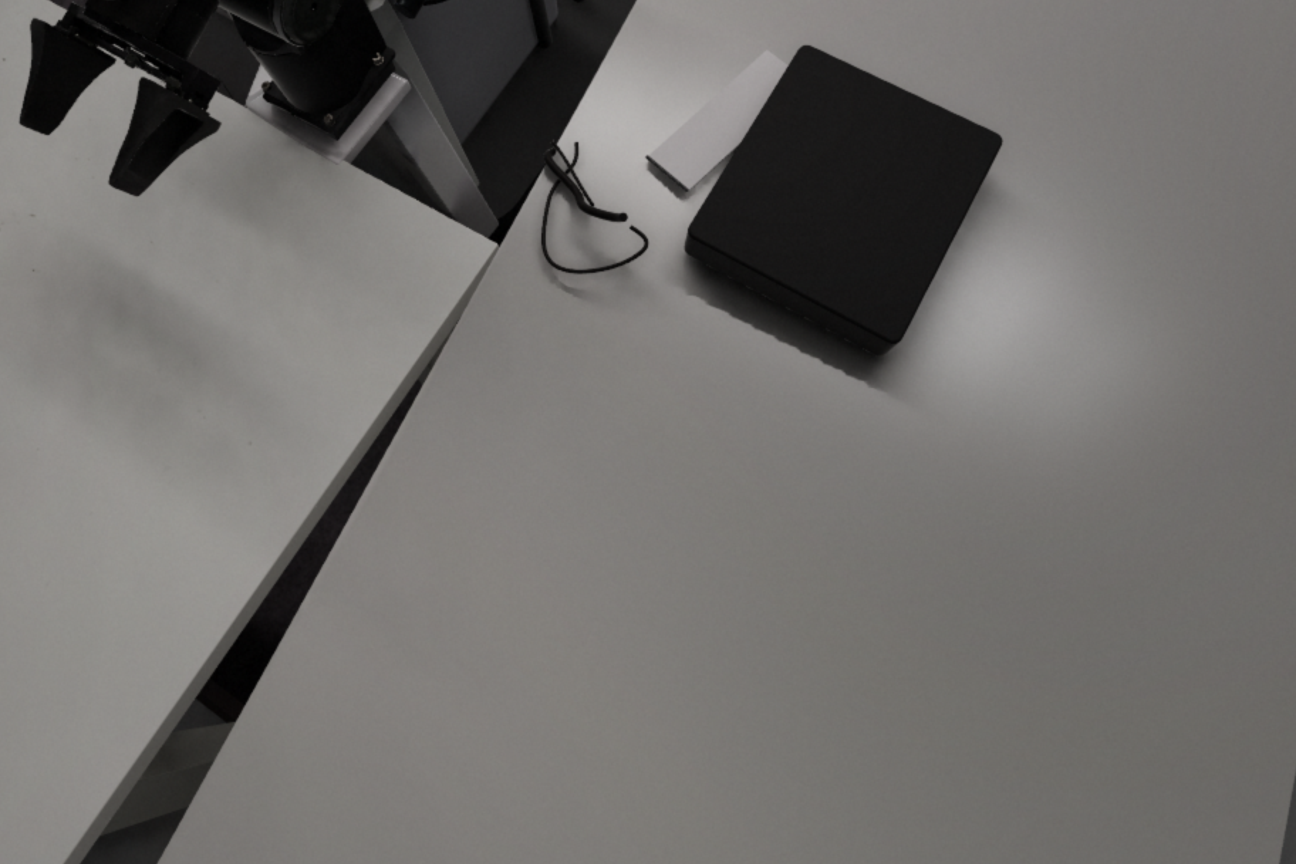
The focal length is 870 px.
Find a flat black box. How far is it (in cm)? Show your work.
Pixel: (854, 236)
Endpoints: (740, 143), (947, 250)
Size in pixels = sqrt((947 - 740)^2 + (250 - 143)^2) = 233 px
Actual size: about 17.6 cm
Distance = focal length * actual size / size in pixels = 870 * 17.6 / 233 = 65.7 cm
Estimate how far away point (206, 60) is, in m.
1.258
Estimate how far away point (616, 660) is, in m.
0.599
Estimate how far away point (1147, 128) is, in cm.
72.8
